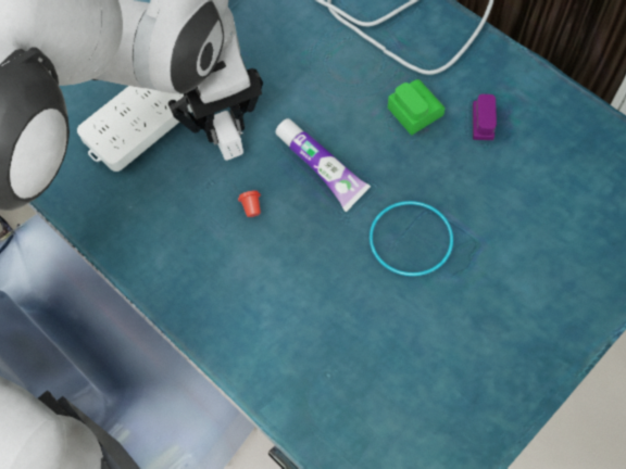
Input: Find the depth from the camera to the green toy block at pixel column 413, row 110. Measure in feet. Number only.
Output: 4.1
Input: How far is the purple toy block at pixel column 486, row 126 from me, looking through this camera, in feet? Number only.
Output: 4.2
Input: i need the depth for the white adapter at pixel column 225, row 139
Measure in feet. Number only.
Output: 4.0
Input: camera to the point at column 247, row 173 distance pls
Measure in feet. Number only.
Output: 4.2
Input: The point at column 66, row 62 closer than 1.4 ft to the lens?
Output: No
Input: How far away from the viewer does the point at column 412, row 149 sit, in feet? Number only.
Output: 4.2
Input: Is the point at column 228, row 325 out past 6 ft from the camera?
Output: No
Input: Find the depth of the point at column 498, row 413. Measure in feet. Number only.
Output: 3.7
